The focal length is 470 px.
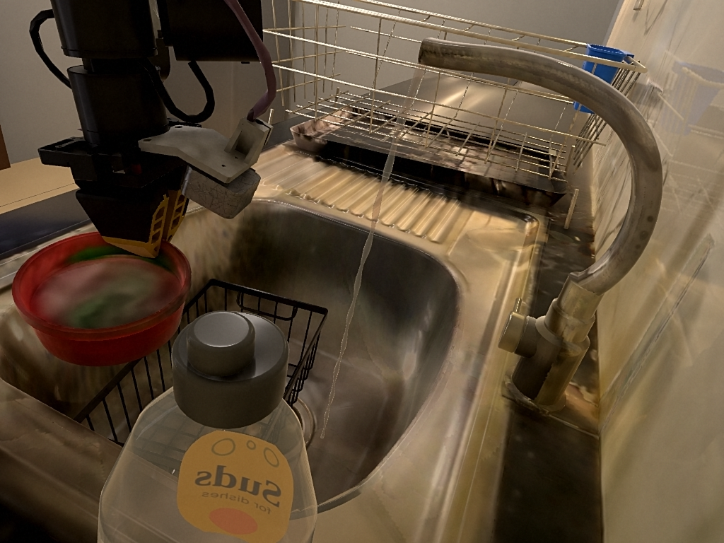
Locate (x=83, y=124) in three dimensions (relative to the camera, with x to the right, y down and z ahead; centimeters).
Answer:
(-19.0, -10.0, 32.0)

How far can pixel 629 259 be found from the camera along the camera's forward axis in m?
0.312

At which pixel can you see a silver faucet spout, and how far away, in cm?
(646,143), 28.1 cm

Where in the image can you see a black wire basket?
(310, 307)

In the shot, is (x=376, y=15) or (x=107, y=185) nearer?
(x=107, y=185)

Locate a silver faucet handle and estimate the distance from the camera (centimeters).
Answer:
[511,340], 37.0 centimeters

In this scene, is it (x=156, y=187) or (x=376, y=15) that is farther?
(x=376, y=15)

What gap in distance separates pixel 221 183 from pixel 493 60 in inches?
7.62

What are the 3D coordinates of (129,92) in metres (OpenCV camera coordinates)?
(-0.153, -0.118, 0.309)

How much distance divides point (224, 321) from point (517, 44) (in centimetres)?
60.5

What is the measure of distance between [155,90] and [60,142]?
0.075 m

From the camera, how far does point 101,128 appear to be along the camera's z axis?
0.314m

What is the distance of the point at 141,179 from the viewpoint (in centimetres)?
31.3

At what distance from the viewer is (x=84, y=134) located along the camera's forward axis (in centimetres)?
32.5

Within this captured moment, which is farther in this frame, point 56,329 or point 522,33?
point 522,33

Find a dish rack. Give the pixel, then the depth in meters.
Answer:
(457, 165), 0.854 meters

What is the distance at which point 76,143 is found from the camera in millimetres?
325

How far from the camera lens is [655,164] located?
0.931 feet

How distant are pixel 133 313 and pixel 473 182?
58.6cm

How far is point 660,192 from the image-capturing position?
0.290 meters

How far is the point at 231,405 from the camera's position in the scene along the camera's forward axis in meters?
0.122
